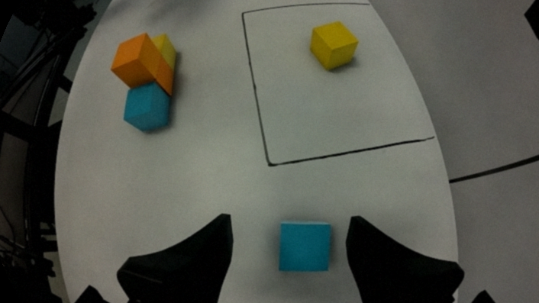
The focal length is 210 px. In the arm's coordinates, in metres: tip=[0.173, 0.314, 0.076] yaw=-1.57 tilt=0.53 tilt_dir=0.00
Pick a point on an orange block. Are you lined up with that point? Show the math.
Orange block: at (141, 52)
Going straight down, the gripper lands at: (287, 219)
Gap right in the picture ≈ -0.155 m
Gap up in the picture ≈ 0.147 m
Picture right, in the arm's axes = (cos(yaw), sin(yaw)) = (cos(-1.57), sin(-1.57)) = (0.001, -1.000)
Picture up, in the arm's axes = (-sin(yaw), cos(yaw)) = (1.000, 0.001)
Move = gap right × picture right + gap up × picture up = -0.155 × (0.001, -1.000) + 0.147 × (1.000, 0.001) = (0.147, 0.155) m
Target = tip + move = (0.173, 0.314) + (0.147, 0.155) = (0.320, 0.469) m
Length of the move = √(0.147² + 0.155²) = 0.214 m
Lined up (within 0.02 m)? 0.214 ≥ 0.02, so no
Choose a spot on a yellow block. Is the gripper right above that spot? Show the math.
Yellow block: at (168, 54)
Going straight down, the gripper lands at: (287, 219)
Gap right in the picture ≈ -0.164 m
Gap up in the picture ≈ 0.190 m
Picture right, in the arm's axes = (cos(yaw), sin(yaw)) = (cos(-1.57), sin(-1.57)) = (0.001, -1.000)
Picture up, in the arm's axes = (-sin(yaw), cos(yaw)) = (1.000, 0.001)
Move = gap right × picture right + gap up × picture up = -0.164 × (0.001, -1.000) + 0.190 × (1.000, 0.001) = (0.190, 0.164) m
Target = tip + move = (0.173, 0.314) + (0.190, 0.164) = (0.363, 0.478) m
Length of the move = √(0.190² + 0.164²) = 0.251 m
Lined up (within 0.02 m)? 0.251 ≥ 0.02, so no
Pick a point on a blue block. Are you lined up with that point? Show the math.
Blue block: at (143, 105)
Going straight down, the gripper lands at: (287, 219)
Gap right in the picture ≈ -0.160 m
Gap up in the picture ≈ 0.103 m
Picture right, in the arm's axes = (cos(yaw), sin(yaw)) = (cos(-1.57), sin(-1.57)) = (0.001, -1.000)
Picture up, in the arm's axes = (-sin(yaw), cos(yaw)) = (1.000, 0.001)
Move = gap right × picture right + gap up × picture up = -0.160 × (0.001, -1.000) + 0.103 × (1.000, 0.001) = (0.103, 0.160) m
Target = tip + move = (0.173, 0.314) + (0.103, 0.160) = (0.276, 0.474) m
Length of the move = √(0.103² + 0.160²) = 0.190 m
Lined up (within 0.02 m)? 0.190 ≥ 0.02, so no
